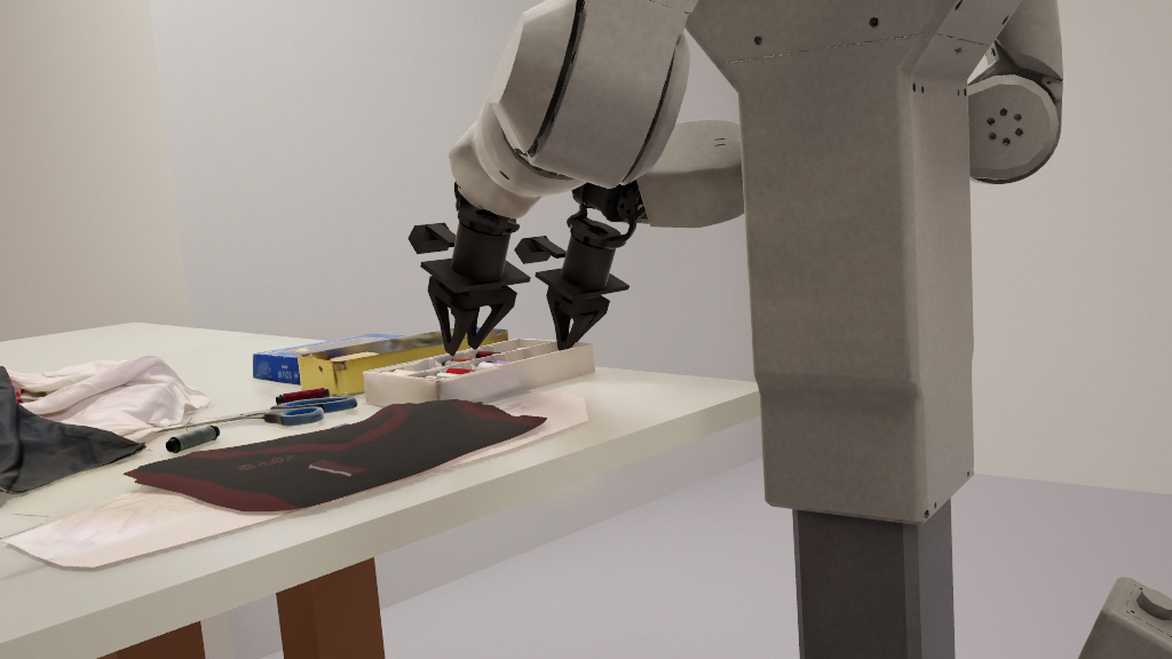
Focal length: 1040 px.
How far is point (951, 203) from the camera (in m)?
0.954
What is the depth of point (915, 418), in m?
0.898
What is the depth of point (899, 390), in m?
0.896
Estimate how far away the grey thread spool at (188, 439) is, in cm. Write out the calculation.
Real size ~ 5.7 cm
Edge pixels: (166, 447), (219, 430)
Size in the image = sqrt((219 - 166)**2 + (447 - 430)**2) = 56 px
Depth = focal length * real size / size in the image = 1040 * 5.7 / 56 = 105.9 cm
